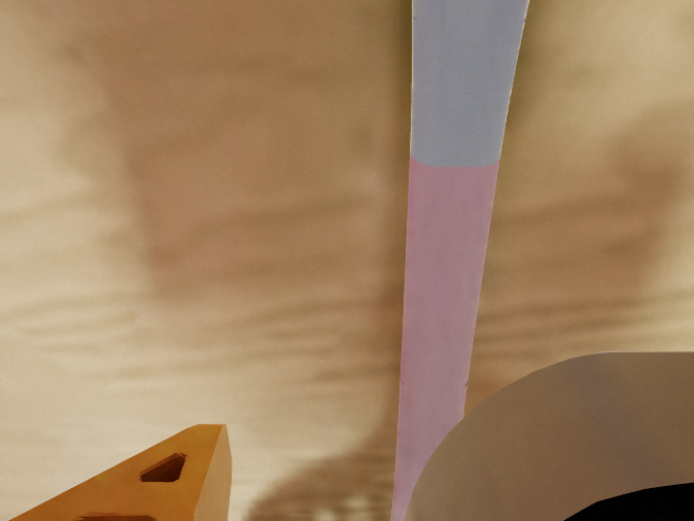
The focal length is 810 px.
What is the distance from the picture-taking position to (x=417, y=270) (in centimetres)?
14.8

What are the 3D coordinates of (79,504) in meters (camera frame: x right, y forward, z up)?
(-0.033, 0.101, -0.030)

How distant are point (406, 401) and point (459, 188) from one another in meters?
0.050

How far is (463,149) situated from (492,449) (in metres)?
0.117

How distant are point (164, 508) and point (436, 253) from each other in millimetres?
67

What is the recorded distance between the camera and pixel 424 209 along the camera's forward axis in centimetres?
14.1

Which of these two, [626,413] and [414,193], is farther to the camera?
[414,193]

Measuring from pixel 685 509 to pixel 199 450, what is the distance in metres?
0.095

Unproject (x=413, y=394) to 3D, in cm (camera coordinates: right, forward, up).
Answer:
(1.3, 16.5, -2.7)

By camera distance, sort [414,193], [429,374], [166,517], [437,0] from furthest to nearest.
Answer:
[429,374]
[414,193]
[437,0]
[166,517]

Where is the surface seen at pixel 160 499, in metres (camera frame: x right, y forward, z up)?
(-0.024, 0.102, -0.030)

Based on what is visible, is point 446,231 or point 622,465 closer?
point 622,465

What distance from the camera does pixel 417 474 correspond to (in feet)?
0.578

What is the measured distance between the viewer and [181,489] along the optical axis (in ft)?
0.340

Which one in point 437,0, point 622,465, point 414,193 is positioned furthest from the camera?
point 414,193

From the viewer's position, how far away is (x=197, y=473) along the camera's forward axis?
0.351 ft

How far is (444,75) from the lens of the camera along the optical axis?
12.7 centimetres

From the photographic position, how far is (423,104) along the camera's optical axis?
5.14 inches

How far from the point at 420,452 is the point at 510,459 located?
158 mm

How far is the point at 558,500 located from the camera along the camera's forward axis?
0.68 inches

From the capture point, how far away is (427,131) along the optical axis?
133mm

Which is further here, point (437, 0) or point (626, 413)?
point (437, 0)
